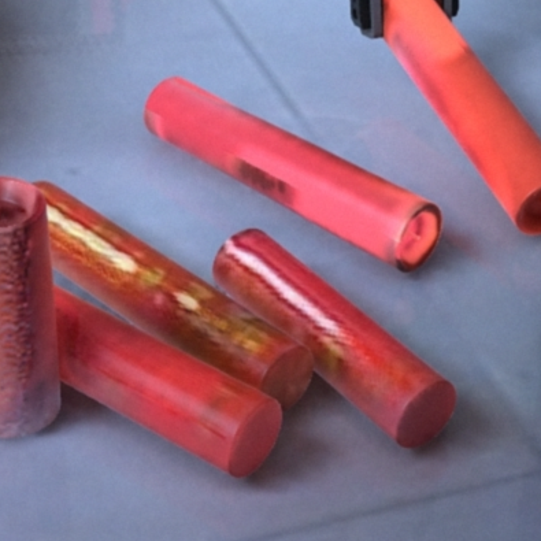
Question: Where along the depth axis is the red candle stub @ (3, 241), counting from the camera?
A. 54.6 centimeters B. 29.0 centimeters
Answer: A

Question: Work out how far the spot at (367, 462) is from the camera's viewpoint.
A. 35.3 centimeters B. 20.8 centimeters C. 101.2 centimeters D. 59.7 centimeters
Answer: D

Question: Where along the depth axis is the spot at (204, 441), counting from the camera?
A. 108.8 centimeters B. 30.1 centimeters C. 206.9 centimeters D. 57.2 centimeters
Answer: D

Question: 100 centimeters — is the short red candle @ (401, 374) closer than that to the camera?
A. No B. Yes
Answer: B

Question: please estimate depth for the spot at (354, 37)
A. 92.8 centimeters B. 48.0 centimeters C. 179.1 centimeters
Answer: A

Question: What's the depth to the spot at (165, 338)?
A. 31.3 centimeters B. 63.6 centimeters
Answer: B

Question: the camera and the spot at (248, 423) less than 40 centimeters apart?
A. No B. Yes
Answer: A

